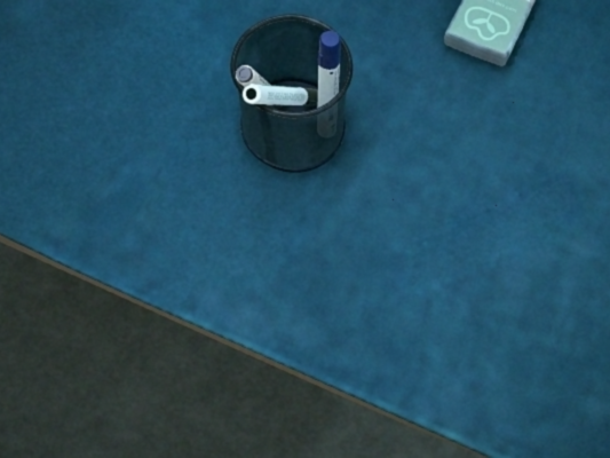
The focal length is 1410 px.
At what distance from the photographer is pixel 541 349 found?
41.95 inches

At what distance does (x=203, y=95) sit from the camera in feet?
3.783

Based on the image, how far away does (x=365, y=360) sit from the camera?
1062 mm

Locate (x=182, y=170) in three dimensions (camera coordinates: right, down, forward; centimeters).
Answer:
(-9.7, -4.7, 112.6)

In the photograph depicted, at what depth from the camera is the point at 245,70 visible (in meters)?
1.004

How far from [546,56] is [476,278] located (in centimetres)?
20.9

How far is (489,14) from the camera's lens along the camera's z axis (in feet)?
3.814

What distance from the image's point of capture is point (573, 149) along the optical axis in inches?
44.67

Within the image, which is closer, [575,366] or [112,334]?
[575,366]

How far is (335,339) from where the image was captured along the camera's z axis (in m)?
1.068

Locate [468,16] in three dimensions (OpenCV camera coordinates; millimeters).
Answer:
(134, -174, 1162)

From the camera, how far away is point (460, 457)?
176.7 cm

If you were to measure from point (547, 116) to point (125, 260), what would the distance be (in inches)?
14.14

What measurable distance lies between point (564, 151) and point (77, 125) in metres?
0.393

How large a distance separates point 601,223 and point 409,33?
8.91 inches

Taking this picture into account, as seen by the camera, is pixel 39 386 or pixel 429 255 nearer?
pixel 429 255
